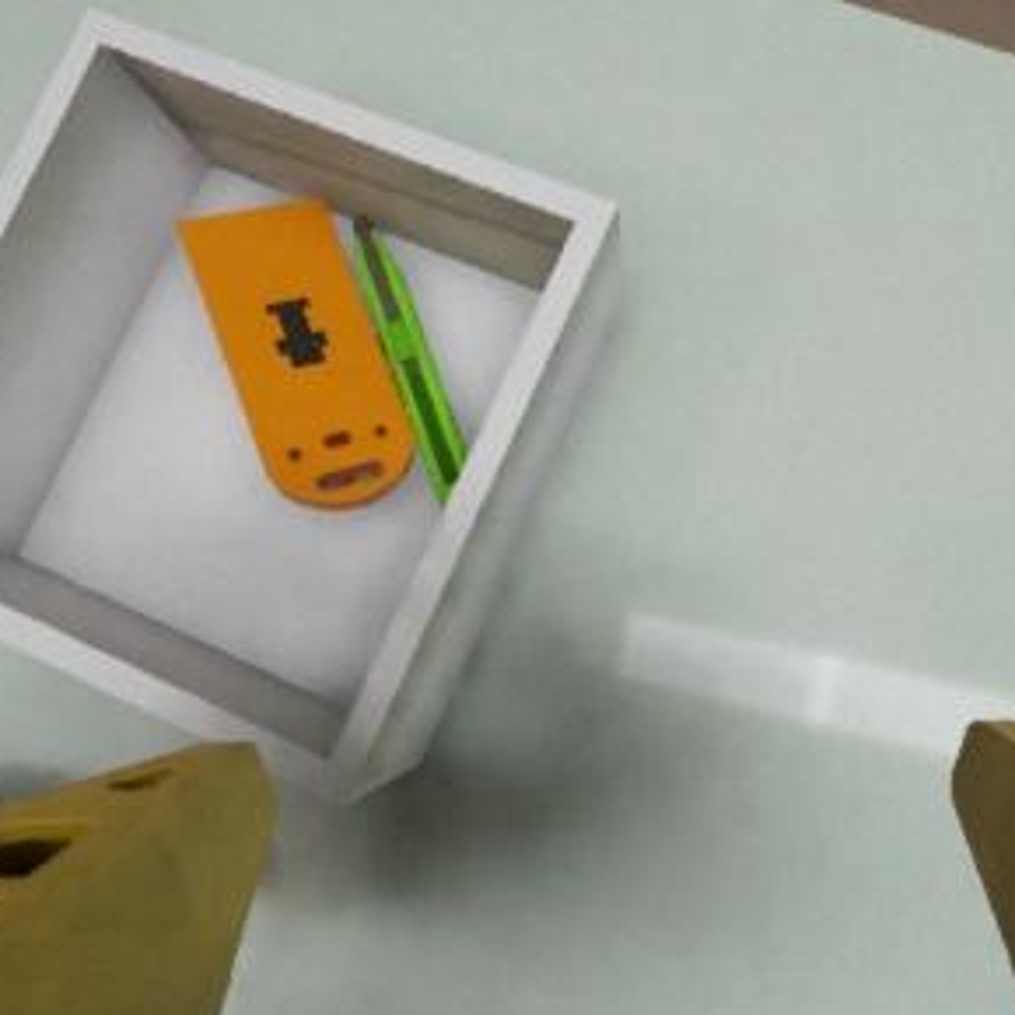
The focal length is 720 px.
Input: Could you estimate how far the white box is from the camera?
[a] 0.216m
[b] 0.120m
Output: a
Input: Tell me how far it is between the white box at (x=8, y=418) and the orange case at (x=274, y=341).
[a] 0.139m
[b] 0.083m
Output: b
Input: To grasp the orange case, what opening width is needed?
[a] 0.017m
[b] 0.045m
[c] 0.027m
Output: b
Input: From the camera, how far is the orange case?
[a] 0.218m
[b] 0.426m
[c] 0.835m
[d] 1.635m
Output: a
